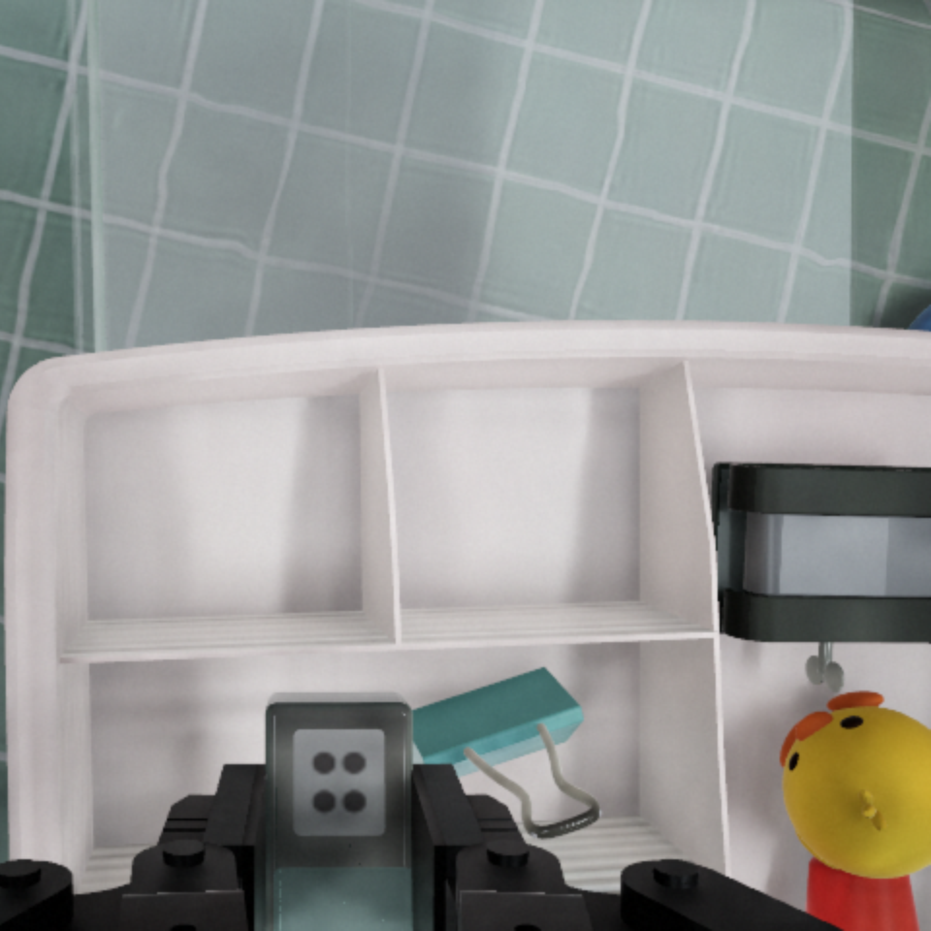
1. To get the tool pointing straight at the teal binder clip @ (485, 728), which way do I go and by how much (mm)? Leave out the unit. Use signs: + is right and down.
[29, -3]
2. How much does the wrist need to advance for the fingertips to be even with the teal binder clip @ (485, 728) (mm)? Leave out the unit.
52
